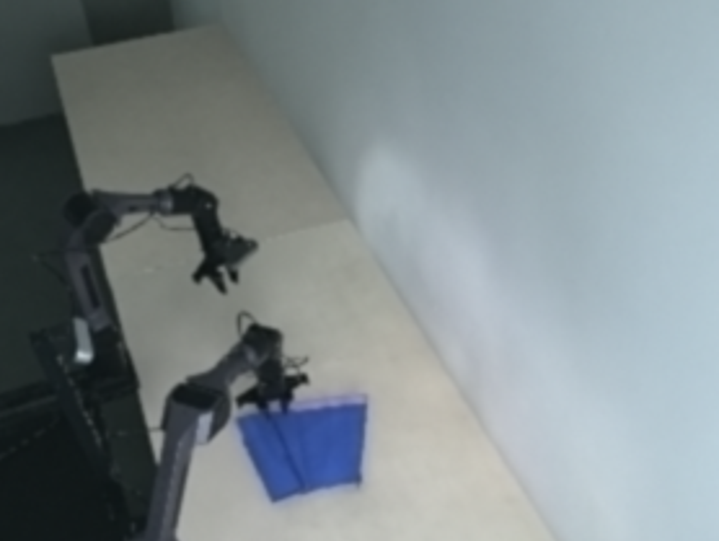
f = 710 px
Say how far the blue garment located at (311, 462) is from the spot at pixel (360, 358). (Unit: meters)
0.32 m
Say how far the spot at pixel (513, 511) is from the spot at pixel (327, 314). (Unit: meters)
0.68 m
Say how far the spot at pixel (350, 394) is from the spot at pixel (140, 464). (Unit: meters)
1.08 m
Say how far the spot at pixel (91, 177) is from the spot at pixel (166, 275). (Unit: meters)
0.56 m
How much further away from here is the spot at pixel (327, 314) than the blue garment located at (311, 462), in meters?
0.35 m
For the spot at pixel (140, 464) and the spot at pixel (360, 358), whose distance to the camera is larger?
The spot at pixel (140, 464)
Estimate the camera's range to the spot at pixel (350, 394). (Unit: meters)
1.61 m
